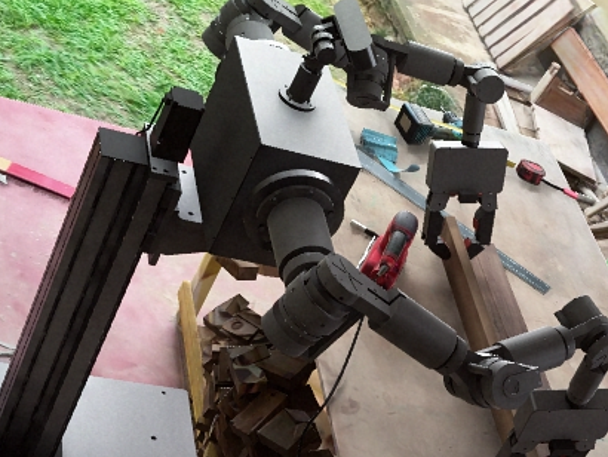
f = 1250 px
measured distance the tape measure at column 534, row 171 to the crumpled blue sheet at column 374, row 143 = 0.51 m
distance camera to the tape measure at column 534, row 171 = 3.51 m
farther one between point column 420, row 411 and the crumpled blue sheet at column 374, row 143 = the crumpled blue sheet at column 374, row 143
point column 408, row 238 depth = 2.80 m
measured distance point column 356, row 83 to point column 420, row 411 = 0.69 m
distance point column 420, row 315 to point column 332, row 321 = 0.14 m
